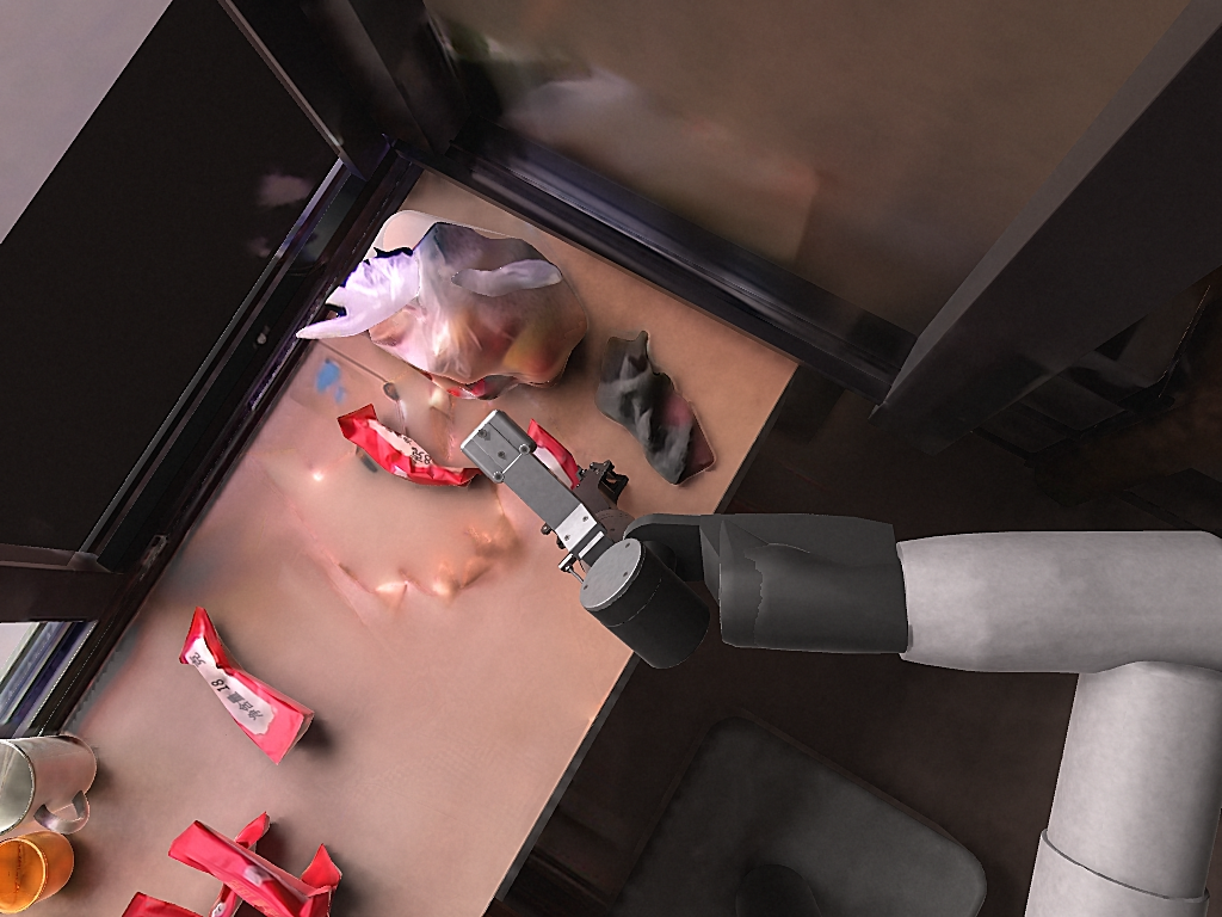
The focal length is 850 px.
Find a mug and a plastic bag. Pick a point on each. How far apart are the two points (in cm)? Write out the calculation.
Mug: pixel (24, 774), depth ≈ 86.9 cm
Plastic bag: pixel (504, 305), depth ≈ 82.5 cm
Difference across the image ≈ 68.2 cm
Depth difference = 86.9 - 82.5 = 4.4 cm
Straight-line distance = √(difference across the image² + depth difference²) = √(68.2² + 4.4²) = 68.3 cm
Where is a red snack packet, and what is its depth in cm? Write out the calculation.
Position in the image: (415, 465)
Edges: (342, 415), (461, 487)
Apparent size = √((461 - 342)² + (487 - 415)²) = 139 px
Physical size ≈ 14.4 cm
Distance from the camera = focal length · physical size / apparent size = 850 · 14.4 / 139 = 88.1 cm
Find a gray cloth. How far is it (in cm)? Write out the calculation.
Position in the image: (630, 377)
Edges: (606, 344), (686, 478)
Apparent size = √((686 - 606)² + (478 - 344)²) = 156 px
Physical size ≈ 16.6 cm
Distance from the camera = focal length · physical size / apparent size = 850 · 16.6 / 156 = 90.4 cm
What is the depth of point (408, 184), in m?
0.97
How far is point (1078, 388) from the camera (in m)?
1.36
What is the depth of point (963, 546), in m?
0.53
